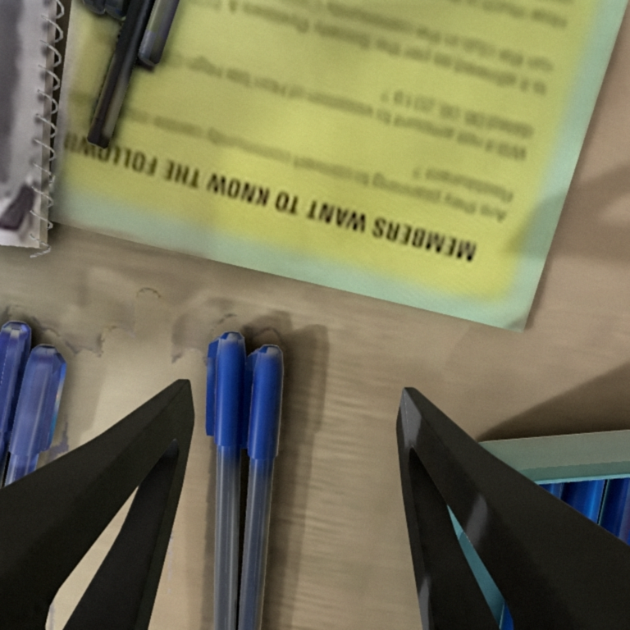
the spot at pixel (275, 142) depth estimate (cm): 16.5
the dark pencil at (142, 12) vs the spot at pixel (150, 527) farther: dark pencil at (142, 12)
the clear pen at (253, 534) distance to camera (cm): 16.8
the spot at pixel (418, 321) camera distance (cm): 17.0
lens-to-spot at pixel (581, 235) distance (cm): 16.6
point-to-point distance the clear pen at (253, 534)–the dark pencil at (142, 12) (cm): 19.3
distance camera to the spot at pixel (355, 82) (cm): 16.2
